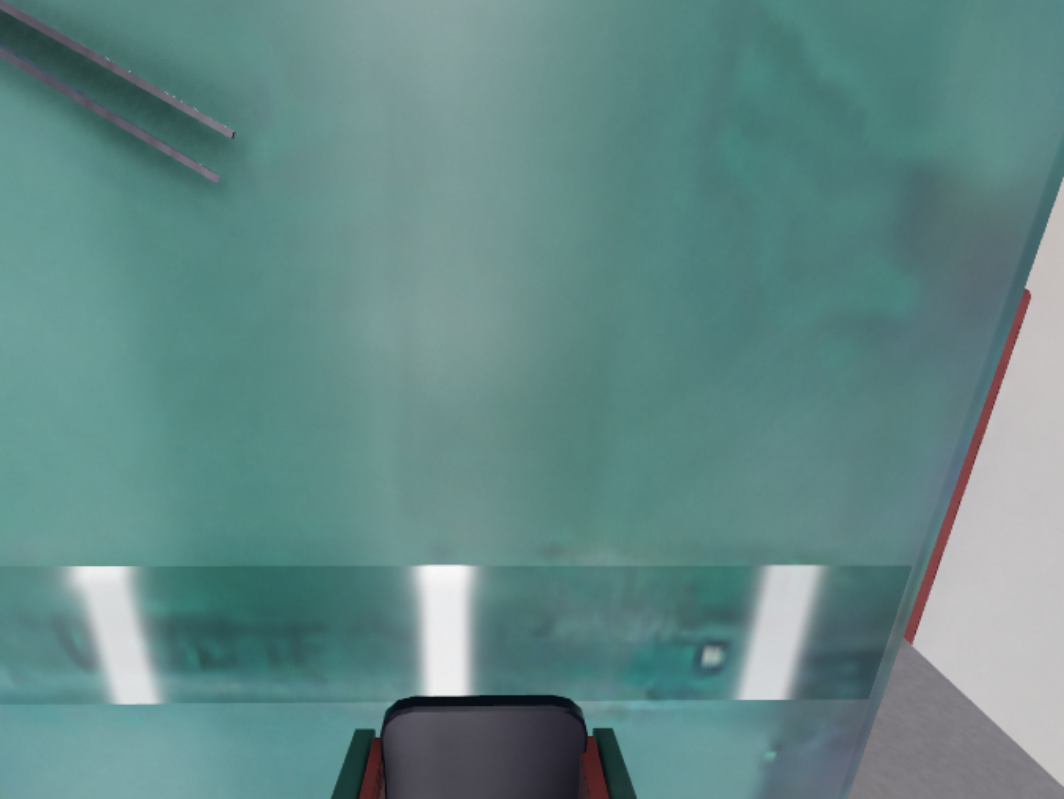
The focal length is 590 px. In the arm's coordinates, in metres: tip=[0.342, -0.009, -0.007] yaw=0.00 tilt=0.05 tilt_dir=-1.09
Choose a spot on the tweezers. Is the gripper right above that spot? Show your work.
Tweezers: at (13, 55)
Going straight down, the gripper lands at: (480, 596)
Error right in the image ~ -0.084 m
Error up in the image ~ 0.123 m
Image right, in the arm's axes = (cos(yaw), sin(yaw)) = (cos(0.00), sin(0.00)) = (1.000, 0.000)
Image up, in the arm's axes = (-sin(yaw), cos(yaw)) = (0.000, 1.000)
Move = error right * image right + error up * image up = -0.084 * (1.000, 0.000) + 0.123 * (0.000, 1.000) = (-0.084, 0.123) m
Goal = tip + move = (0.342, -0.009) + (-0.084, 0.123) = (0.258, 0.114) m
Length of the move = sqrt((-0.084)**2 + 0.123**2) = 0.149 m
Lined up (within 0.02 m)? 0.149 >= 0.02, so no
